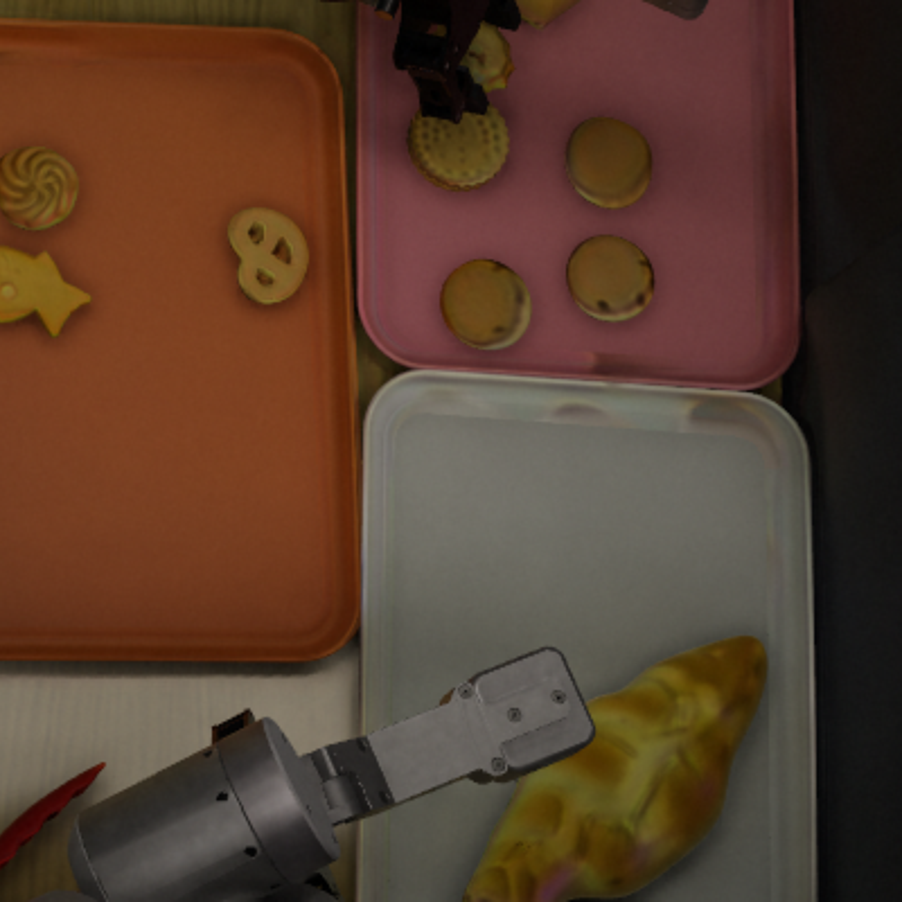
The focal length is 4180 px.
Q1. 0.019 meters: is the round cookie at 494,294 wider than that? Answer in JSON.
A1. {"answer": true}

Q2. Not the length, the width: how wide is the brown round cookie at 616,170, in meters? Answer in JSON.
A2. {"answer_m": 0.04}

